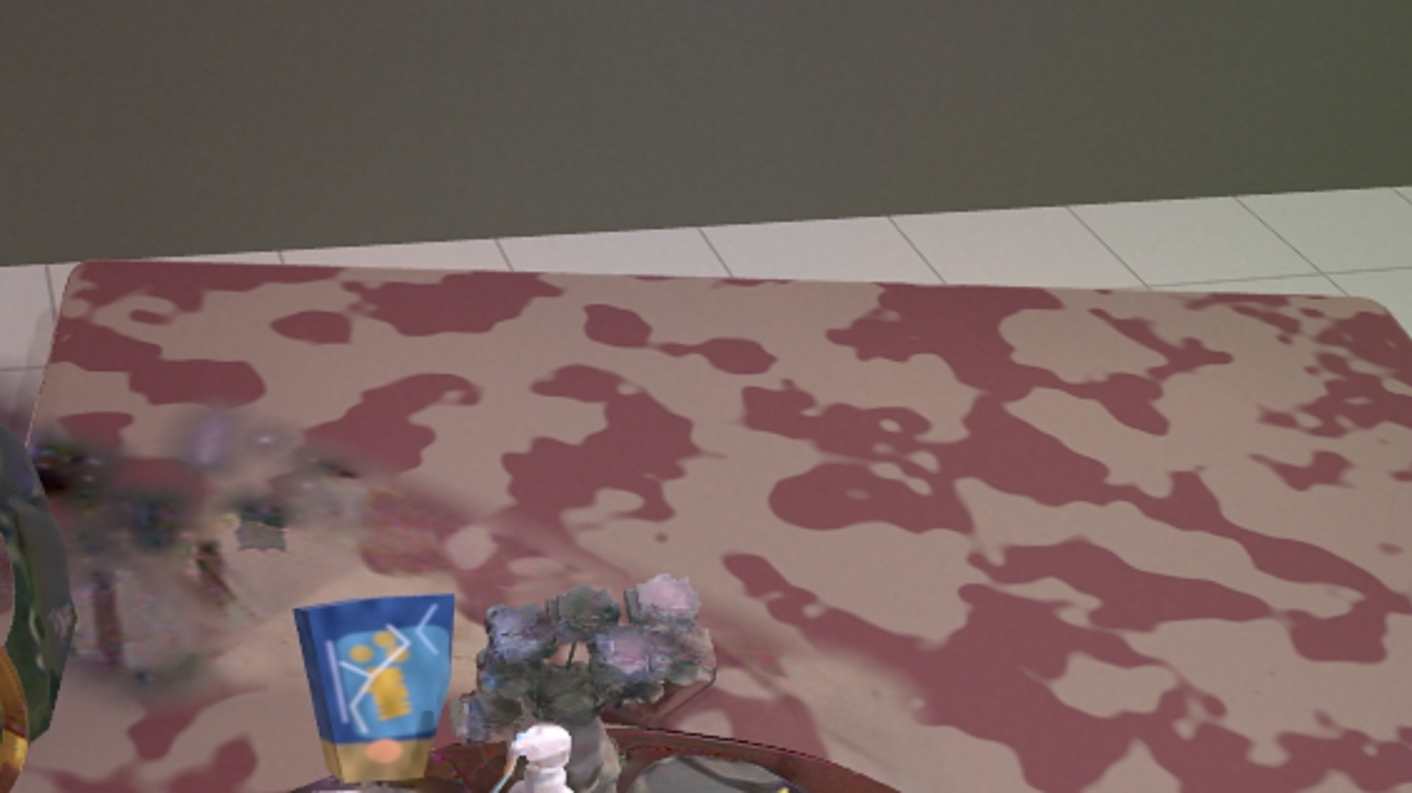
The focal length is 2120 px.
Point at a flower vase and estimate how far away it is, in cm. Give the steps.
Position in the image: (500, 669)
Opposite edges: (451, 721), (715, 659)
Size in pixels = √((715 - 451)² + (721 - 659)²) = 271 px
Actual size ≈ 17.8 cm
Depth = focal length × actual size / size in pixels = 2120 × 17.8 / 271 = 139.2 cm
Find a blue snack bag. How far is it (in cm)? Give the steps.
Position in the image: (348, 652)
Opposite edges: (372, 598), (384, 780)
Size in pixels = √((384 - 372)² + (780 - 598)²) = 182 px
Actual size ≈ 11.8 cm
Depth = focal length × actual size / size in pixels = 2120 × 11.8 / 182 = 137.5 cm
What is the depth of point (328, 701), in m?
1.38
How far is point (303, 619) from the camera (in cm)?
139.2
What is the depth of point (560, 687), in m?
1.37
